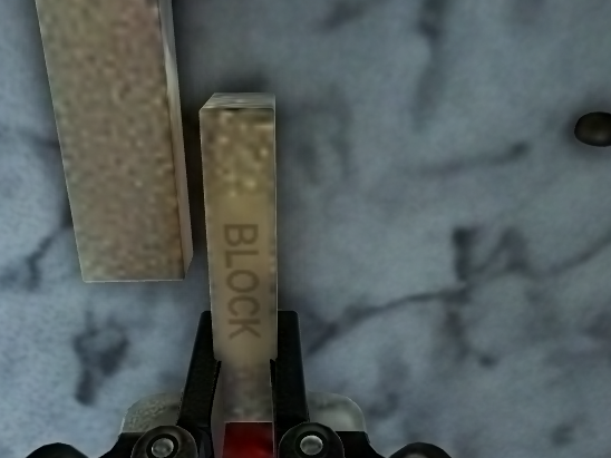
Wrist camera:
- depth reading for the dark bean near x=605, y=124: 12.1 cm
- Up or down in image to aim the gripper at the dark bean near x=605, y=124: Up
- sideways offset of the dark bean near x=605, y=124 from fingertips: Right by 8.3 cm
